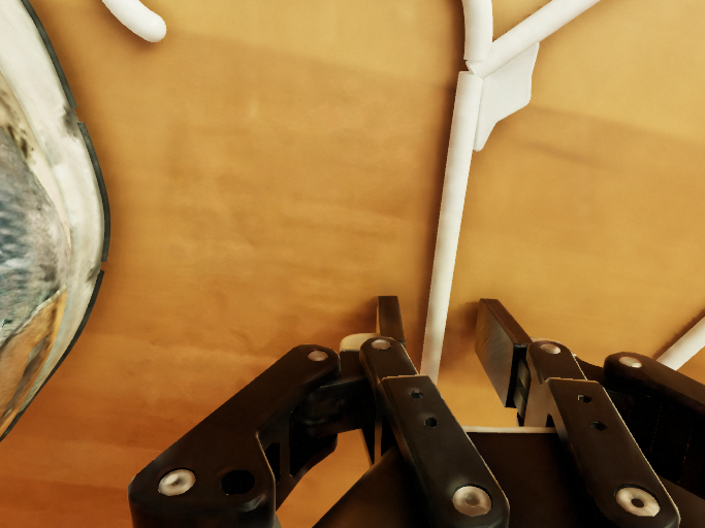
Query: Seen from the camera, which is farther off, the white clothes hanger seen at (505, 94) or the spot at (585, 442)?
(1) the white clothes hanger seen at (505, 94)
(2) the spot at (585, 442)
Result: 1
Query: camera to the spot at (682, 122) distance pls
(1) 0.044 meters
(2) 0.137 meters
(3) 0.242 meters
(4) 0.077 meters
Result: 2
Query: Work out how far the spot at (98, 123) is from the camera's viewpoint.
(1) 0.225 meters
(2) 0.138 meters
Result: 2
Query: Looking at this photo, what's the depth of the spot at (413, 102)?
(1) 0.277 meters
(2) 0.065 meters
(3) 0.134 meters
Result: 3
